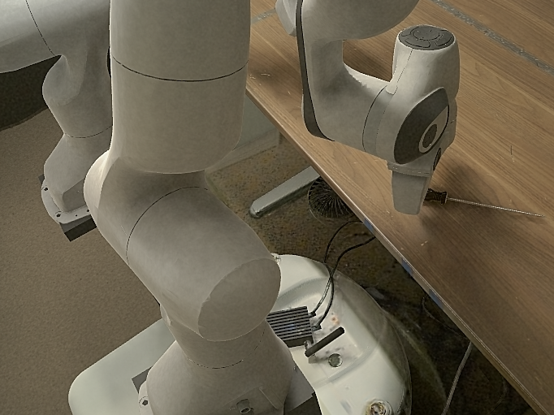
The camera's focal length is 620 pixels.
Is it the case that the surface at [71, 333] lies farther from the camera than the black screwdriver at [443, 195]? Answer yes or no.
yes
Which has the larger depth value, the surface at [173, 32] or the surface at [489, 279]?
the surface at [489, 279]
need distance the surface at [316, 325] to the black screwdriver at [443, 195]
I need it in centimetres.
58.5 centimeters
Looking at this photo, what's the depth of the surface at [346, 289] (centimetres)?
154.0 centimeters
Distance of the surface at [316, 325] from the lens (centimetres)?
147.3 centimeters
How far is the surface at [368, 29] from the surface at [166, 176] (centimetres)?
24.4 centimeters
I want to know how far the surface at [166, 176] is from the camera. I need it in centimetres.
57.3 centimeters
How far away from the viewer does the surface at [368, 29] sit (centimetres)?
60.9 centimeters
